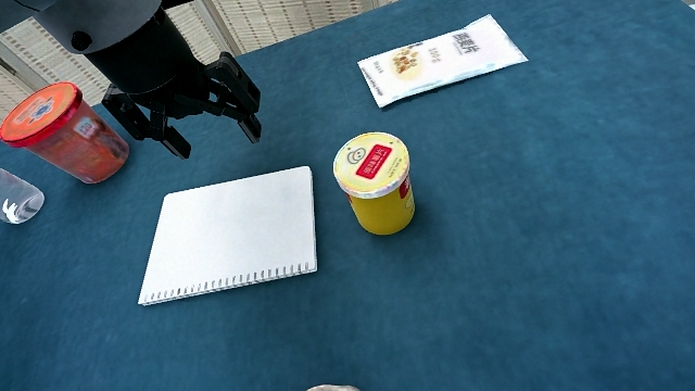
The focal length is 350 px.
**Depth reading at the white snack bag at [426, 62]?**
I'd say 49.0 cm.

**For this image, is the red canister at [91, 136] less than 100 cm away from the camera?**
yes

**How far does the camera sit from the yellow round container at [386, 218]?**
I'd say 35.0 cm.

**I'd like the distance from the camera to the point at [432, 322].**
Looks like 32.0 cm.

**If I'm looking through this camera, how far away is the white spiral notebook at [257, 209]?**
43.0 cm, roughly.

